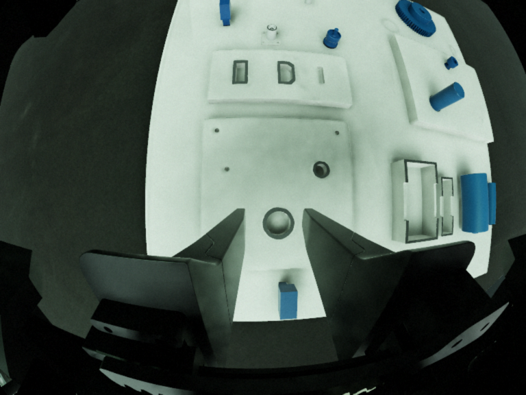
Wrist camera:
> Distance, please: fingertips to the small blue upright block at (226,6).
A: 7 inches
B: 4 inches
A
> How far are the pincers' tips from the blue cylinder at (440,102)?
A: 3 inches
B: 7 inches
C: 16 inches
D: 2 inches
B
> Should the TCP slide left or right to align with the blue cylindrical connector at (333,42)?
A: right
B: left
A
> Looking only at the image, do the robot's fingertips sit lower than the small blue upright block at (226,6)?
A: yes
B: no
A
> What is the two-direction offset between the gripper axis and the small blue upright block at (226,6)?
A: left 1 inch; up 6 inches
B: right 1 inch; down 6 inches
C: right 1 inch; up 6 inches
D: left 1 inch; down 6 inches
A
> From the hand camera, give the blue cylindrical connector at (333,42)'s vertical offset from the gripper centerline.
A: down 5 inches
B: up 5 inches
B
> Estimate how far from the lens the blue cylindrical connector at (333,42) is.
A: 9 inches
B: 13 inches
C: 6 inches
C
